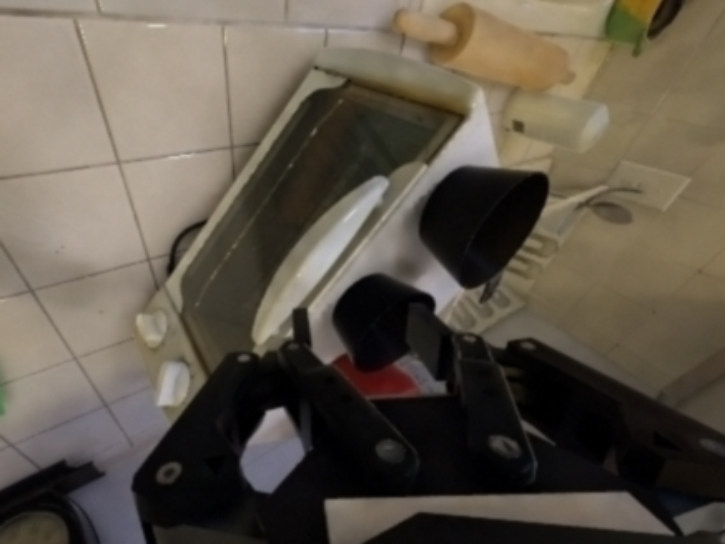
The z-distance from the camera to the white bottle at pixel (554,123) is twenty-three inches.
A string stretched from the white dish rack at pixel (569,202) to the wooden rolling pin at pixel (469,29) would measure seventeen inches.
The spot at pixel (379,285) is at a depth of nine inches.
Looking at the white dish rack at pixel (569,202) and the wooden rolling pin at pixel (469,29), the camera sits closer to the wooden rolling pin.
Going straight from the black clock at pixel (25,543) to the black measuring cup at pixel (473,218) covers twenty-four inches.
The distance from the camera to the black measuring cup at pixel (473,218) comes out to nine inches.
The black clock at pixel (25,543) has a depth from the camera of twelve inches.
